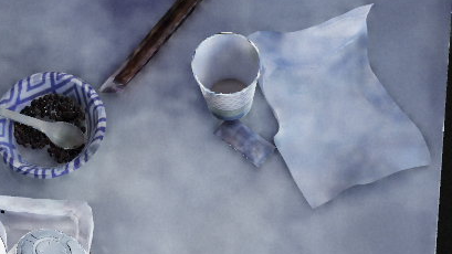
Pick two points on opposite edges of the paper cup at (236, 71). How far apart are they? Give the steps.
Actual size ≈ 8.4 cm
Endpoints: (201, 88), (261, 60)
Size in pixels = √((261 − 201)² + (88 − 60)²) = 66 px
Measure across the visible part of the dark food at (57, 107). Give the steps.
Actual size ≈ 7.1 cm
Endpoints: (30, 103), (82, 112)
Size in pixels = √((82 − 30)² + (112 − 103)²) = 53 px
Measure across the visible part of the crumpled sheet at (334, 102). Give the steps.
Actual size ≈ 21.2 cm
Endpoints: (307, 28), (365, 184)
Size in pixels = √((365 − 307)² + (184 − 28)²) = 166 px
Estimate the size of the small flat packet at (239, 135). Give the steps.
Actual size ≈ 7.5 cm
Endpoints: (222, 123), (267, 157)
Size in pixels = √((267 − 222)² + (157 − 123)²) = 56 px
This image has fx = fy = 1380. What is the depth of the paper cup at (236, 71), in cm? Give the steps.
Depth = focal length × actual size / size in pixels = 1380 × 8.4 / 66 = 175.6 cm
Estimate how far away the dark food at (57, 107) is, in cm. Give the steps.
Depth = focal length × actual size / size in pixels = 1380 × 7.1 / 53 = 184.9 cm
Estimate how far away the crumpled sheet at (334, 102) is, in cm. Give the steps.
Depth = focal length × actual size / size in pixels = 1380 × 21.2 / 166 = 176.2 cm
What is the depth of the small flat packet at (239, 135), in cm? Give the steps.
Depth = focal length × actual size / size in pixels = 1380 × 7.5 / 56 = 184.8 cm
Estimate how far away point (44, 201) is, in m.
1.687
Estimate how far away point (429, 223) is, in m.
1.728
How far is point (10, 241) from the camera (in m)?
1.739
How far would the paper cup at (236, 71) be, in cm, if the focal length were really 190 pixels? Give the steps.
Depth = focal length × actual size / size in pixels = 190 × 8.4 / 66 = 24.2 cm
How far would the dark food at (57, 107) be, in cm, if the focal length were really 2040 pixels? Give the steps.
Depth = focal length × actual size / size in pixels = 2040 × 7.1 / 53 = 273.3 cm
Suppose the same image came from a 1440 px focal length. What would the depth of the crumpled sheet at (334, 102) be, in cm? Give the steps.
Depth = focal length × actual size / size in pixels = 1440 × 21.2 / 166 = 183.9 cm
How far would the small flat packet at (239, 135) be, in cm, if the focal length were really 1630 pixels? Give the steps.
Depth = focal length × actual size / size in pixels = 1630 × 7.5 / 56 = 218.3 cm
